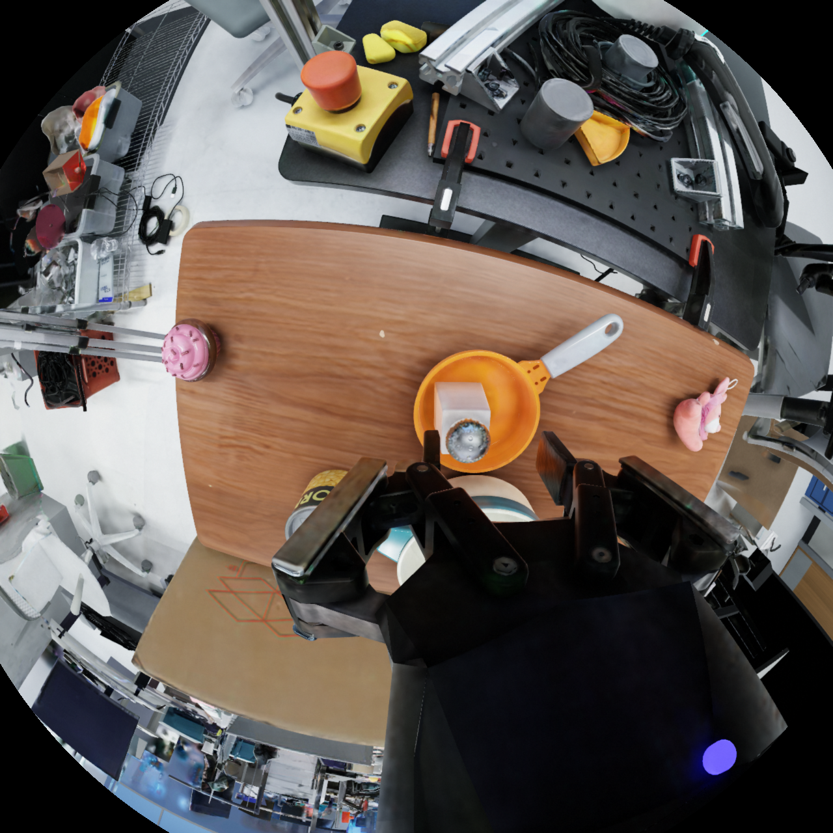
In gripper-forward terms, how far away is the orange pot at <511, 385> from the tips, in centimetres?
approx. 8.5 centimetres

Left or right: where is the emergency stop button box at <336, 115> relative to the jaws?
left

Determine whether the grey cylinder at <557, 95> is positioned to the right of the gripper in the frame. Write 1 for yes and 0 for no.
1

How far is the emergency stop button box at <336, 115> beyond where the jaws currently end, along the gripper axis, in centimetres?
approx. 7.8 centimetres

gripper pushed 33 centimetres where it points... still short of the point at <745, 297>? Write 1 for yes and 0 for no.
0

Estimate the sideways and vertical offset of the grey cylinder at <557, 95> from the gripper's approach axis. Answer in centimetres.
right 6.2 centimetres and up 24.0 centimetres

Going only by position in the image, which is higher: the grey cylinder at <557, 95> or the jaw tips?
the grey cylinder at <557, 95>

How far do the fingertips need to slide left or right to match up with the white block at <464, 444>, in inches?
left 0.5 inches

